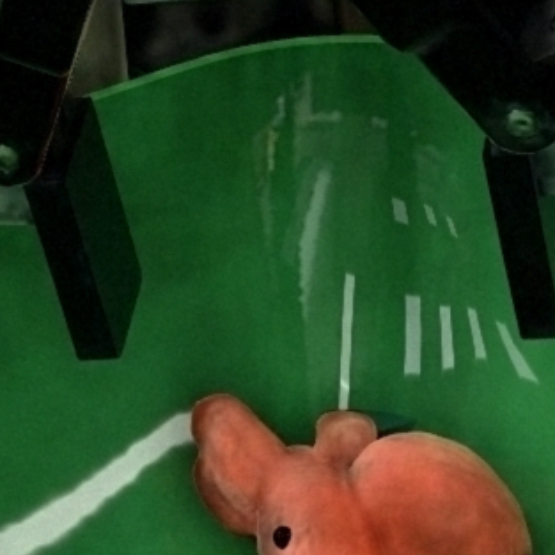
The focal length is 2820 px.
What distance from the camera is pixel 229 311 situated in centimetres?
52.6

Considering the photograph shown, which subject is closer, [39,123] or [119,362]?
[39,123]

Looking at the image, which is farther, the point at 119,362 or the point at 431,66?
the point at 119,362

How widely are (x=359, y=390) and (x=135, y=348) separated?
0.043 m

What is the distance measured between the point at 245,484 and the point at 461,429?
1.72 inches

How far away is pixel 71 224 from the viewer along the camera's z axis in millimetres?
429

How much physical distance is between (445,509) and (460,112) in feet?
0.275

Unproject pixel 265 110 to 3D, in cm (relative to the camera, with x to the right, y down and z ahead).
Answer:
(-0.2, -3.1, 52.7)

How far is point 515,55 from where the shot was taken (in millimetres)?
394

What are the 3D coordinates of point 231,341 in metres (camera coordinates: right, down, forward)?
(-0.009, 0.012, 0.525)

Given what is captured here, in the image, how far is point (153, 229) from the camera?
520 mm

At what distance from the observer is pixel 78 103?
0.438 meters

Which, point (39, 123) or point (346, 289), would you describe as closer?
point (39, 123)

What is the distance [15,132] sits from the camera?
1.364ft

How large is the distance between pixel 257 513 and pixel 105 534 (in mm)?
29

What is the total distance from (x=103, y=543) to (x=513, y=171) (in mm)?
135

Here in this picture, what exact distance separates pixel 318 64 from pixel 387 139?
1.9 cm

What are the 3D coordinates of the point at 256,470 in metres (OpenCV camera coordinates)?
(-0.004, 0.034, 0.500)

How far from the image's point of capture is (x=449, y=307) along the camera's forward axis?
523mm

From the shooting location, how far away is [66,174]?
1.396ft

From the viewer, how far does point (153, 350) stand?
0.519 meters
